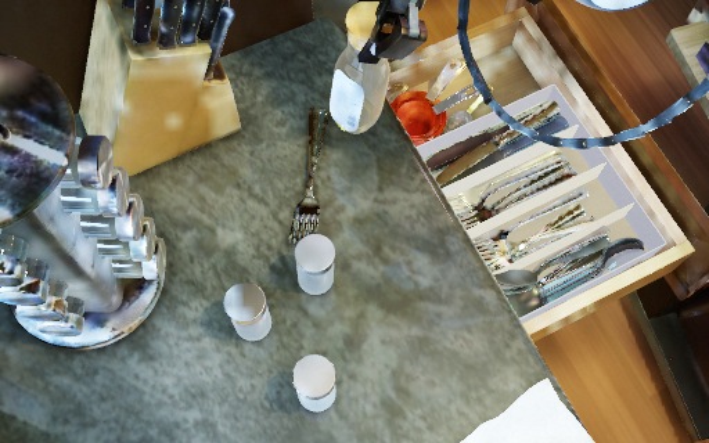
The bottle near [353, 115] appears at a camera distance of 908 millimeters.
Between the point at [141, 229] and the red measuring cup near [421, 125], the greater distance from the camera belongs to the red measuring cup near [421, 125].
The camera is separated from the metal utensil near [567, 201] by 1144 millimeters.
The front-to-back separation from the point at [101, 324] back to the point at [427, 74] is 317 millimeters.
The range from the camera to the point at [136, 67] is 809 millimeters.
